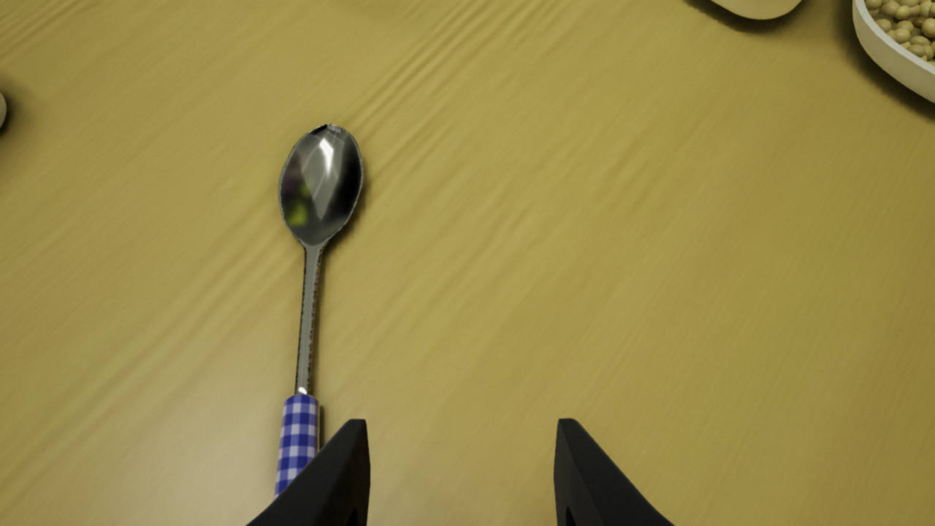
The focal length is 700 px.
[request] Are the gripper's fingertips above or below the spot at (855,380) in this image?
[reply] below
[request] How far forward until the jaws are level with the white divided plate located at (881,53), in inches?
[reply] approximately 6.1 in
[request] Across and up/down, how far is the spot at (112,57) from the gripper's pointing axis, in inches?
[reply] left: 5.1 in, up: 1.1 in
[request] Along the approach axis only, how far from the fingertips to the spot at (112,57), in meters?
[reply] approximately 0.170 m
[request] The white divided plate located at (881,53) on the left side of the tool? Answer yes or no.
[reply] no
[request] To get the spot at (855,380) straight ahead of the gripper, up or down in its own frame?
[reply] down
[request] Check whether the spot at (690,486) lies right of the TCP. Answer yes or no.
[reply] yes
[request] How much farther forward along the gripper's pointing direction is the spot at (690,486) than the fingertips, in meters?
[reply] approximately 0.040 m
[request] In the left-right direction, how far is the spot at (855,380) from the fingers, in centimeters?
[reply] right: 11.1 cm
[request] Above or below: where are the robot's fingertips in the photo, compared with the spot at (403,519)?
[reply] above
